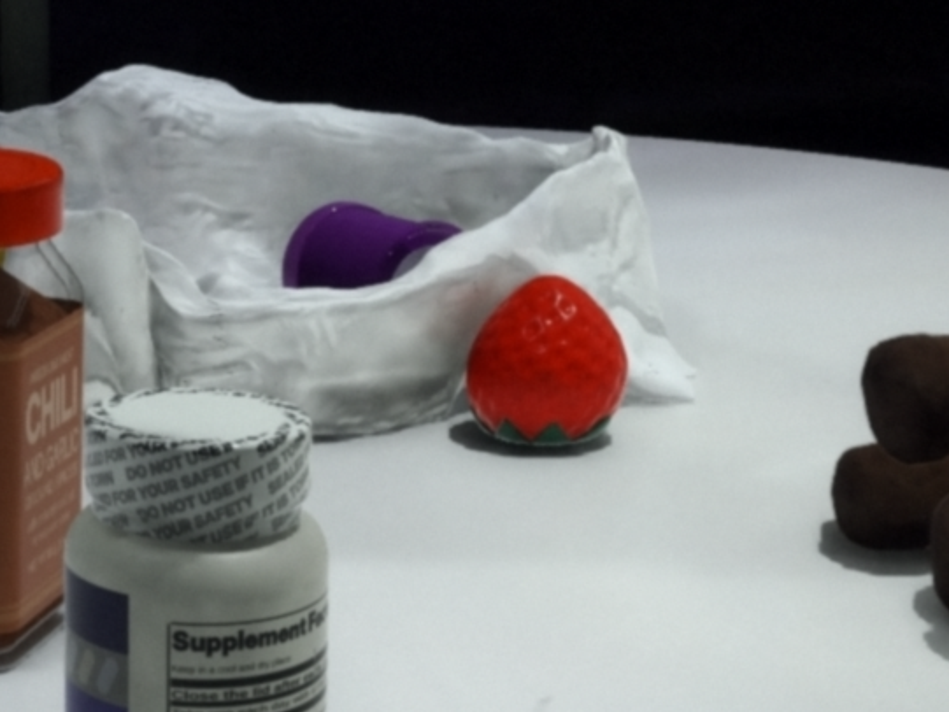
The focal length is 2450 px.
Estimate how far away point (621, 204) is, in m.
0.789
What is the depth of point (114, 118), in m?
0.878
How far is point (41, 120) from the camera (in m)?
0.879
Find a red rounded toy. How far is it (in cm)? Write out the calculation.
Position in the image: (544, 360)
Edge pixels: (547, 275), (547, 445)
Apparent span = 445 - 275 = 170 px
Real span ~ 4.8 cm
Distance = focal length * real span / apparent span = 2450 * 4.8 / 170 = 69.2 cm
